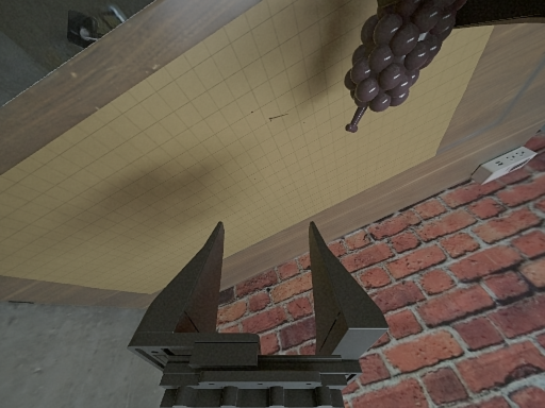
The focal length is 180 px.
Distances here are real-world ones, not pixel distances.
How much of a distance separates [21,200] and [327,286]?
1.377 ft

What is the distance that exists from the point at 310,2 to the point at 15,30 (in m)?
1.155

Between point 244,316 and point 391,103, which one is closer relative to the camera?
point 391,103

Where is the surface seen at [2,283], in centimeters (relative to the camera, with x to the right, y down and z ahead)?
(-55.3, 16.3, 36.1)

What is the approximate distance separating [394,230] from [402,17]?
2.269 ft

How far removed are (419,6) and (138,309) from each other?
0.978 m

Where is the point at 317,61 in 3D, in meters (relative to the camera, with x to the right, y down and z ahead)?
(0.059, -0.188, 0.231)

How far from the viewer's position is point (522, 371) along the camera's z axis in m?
0.422

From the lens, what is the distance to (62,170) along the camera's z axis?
0.238 metres

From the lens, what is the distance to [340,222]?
62.2 centimetres

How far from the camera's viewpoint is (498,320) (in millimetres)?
472

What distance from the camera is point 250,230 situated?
19.02 inches

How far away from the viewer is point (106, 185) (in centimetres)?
27.1

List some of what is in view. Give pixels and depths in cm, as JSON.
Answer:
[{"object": "white small box", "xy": [516, 154], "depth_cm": 58.3}]

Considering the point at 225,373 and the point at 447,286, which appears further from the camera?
the point at 447,286

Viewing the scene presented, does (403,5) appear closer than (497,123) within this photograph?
Yes

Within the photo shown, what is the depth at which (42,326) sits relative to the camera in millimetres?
440

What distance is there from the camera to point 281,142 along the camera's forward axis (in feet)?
1.008
